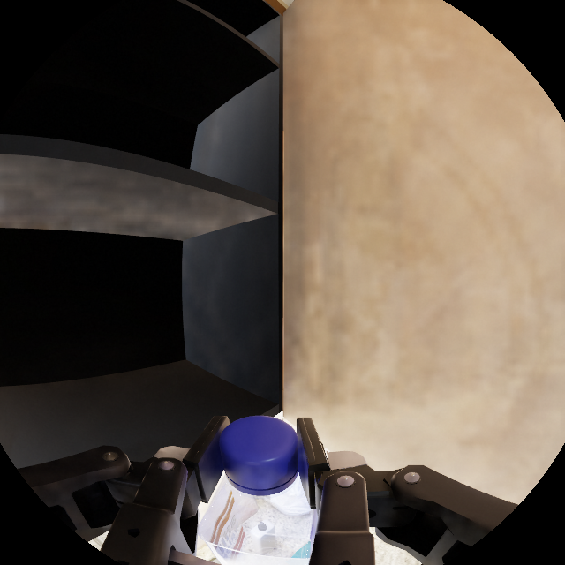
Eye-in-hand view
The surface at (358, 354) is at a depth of 0.181 metres.
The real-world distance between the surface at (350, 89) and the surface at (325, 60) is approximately 0.100 metres.
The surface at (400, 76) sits 0.117 metres from the camera.
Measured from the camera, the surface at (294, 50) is 0.255 metres away.
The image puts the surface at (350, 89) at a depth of 0.170 metres.
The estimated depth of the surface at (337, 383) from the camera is 0.202 metres.
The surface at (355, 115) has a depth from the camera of 0.171 metres.
